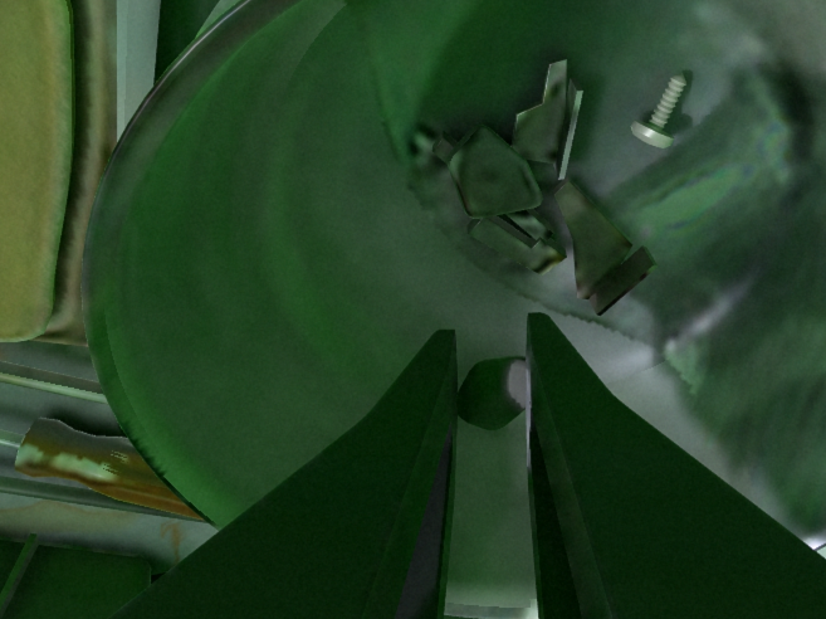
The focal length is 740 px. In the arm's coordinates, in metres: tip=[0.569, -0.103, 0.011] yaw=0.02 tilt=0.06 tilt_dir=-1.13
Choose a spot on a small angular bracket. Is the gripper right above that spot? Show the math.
Small angular bracket: pixel (596, 237)
Where the gripper would land: (488, 241)
Offset right in the image ≈ 0.022 m
Offset up in the image ≈ 0.000 m
Image right, in the arm's axes = (cos(yaw), sin(yaw)) = (cos(0.02), sin(0.02)) = (1.000, 0.020)
Image up, in the arm's axes = (-sin(yaw), cos(yaw)) = (-0.020, 1.000)
Move = offset right · image right + offset up · image up = 0.022 · (1.000, 0.020) + 0.000 · (-0.020, 1.000) = (0.022, 0.000) m
Target = tip + move = (0.569, -0.103) + (0.022, 0.000) = (0.591, -0.103) m
Length of the move = √(0.022² + 0.000²) = 0.022 m
Lined up (within 0.02 m)? 0.022 ≥ 0.02, so no
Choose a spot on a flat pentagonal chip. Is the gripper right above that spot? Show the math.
Flat pentagonal chip: pixel (506, 190)
Where the gripper would land: (488, 241)
Offset right in the image ≈ 0.003 m
Offset up in the image ≈ 0.013 m
Image right, in the arm's axes = (cos(yaw), sin(yaw)) = (cos(0.02), sin(0.02)) = (1.000, 0.020)
Image up, in the arm's axes = (-sin(yaw), cos(yaw)) = (-0.020, 1.000)
Move = offset right · image right + offset up · image up = 0.003 · (1.000, 0.020) + 0.013 · (-0.020, 1.000) = (0.003, 0.013) m
Target = tip + move = (0.569, -0.103) + (0.003, 0.013) = (0.572, -0.090) m
Length of the move = √(0.003² + 0.013²) = 0.013 m
Lined up (within 0.02 m)? 0.013 < 0.02, so yes
